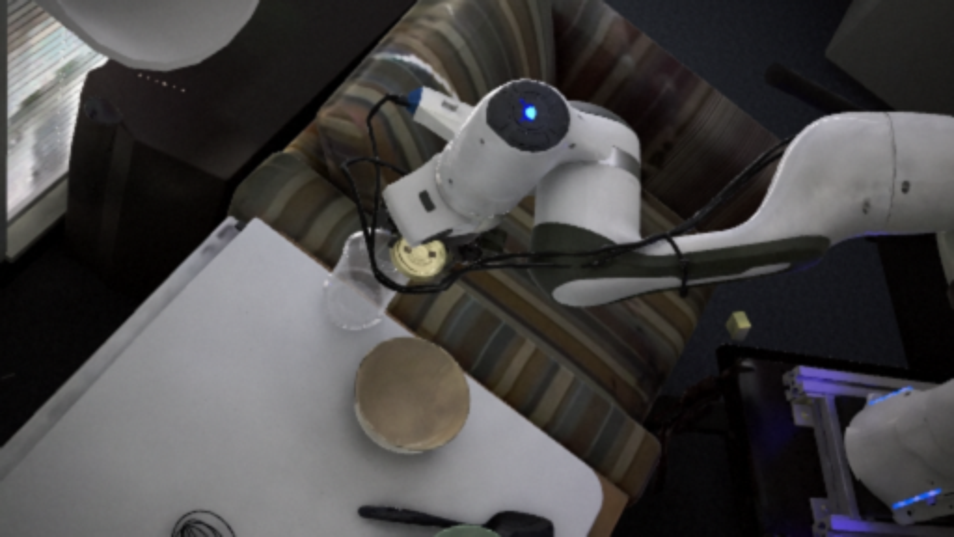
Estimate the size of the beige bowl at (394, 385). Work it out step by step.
Real span ~ 14.4 cm
Opposite edges: (354, 395), (469, 395)
Span in the image = 469 - 354 = 115 px
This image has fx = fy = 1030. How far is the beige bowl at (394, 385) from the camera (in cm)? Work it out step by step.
Depth = focal length * real span / span in the image = 1030 * 14.4 / 115 = 129.0 cm
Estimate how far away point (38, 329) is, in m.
1.894
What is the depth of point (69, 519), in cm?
112.7
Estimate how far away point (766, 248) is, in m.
0.883
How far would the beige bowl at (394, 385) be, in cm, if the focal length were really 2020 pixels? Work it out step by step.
Depth = focal length * real span / span in the image = 2020 * 14.4 / 115 = 252.9 cm
